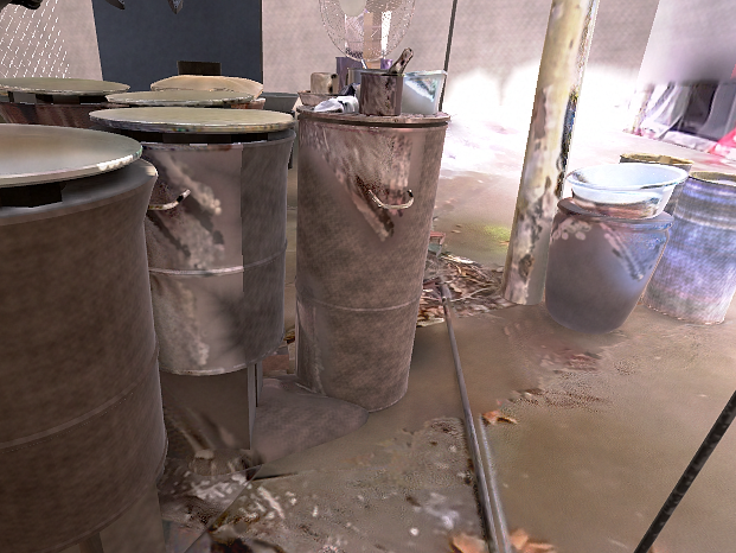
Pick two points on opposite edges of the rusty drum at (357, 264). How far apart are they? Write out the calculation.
Physical span ≈ 33.9 cm
Edges: (296, 262), (424, 268)
Apparent span = √((424 - 296)² + (268 - 262)²) = 128 px
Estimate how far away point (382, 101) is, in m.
1.03
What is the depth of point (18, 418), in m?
0.55
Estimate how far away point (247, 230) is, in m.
0.93
